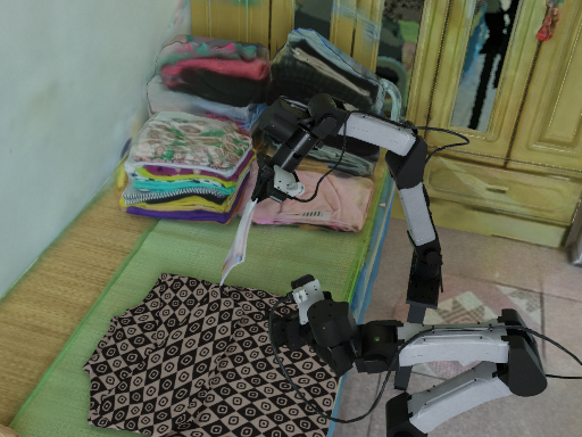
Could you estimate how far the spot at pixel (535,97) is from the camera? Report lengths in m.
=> 2.30 metres
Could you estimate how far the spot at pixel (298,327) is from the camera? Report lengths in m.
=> 1.23 metres
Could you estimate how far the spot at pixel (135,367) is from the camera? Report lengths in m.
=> 1.52 metres
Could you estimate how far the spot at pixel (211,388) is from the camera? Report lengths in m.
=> 1.48 metres
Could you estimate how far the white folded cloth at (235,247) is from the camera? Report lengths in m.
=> 1.53 metres
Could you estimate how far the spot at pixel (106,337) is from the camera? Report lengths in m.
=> 1.59 metres
